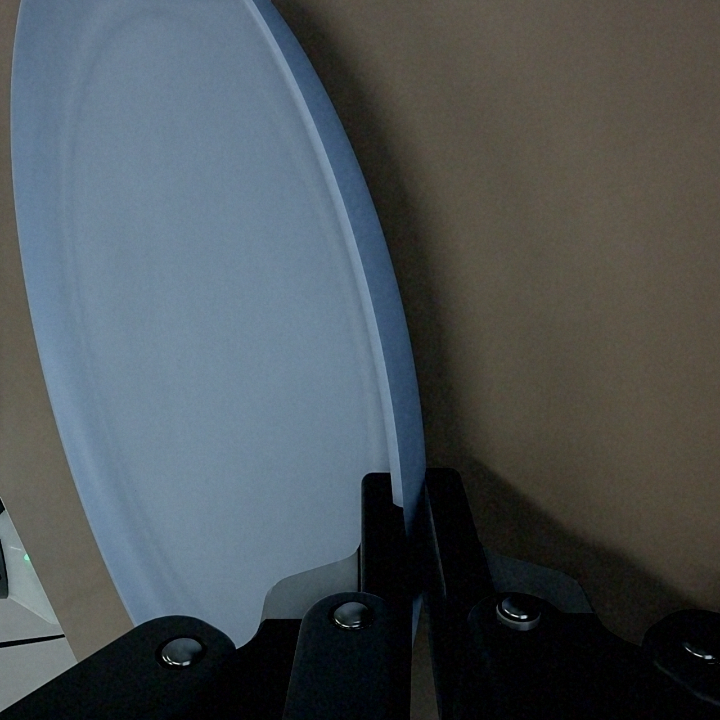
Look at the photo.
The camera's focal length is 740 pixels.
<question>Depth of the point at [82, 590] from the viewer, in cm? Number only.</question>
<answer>46.3</answer>
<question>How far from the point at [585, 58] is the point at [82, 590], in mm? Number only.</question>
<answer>456</answer>
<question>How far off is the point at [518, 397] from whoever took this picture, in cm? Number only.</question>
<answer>12.2</answer>
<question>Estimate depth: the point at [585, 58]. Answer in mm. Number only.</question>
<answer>101</answer>
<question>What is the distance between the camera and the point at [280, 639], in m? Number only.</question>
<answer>0.089</answer>
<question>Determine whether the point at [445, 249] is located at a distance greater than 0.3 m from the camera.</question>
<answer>no</answer>
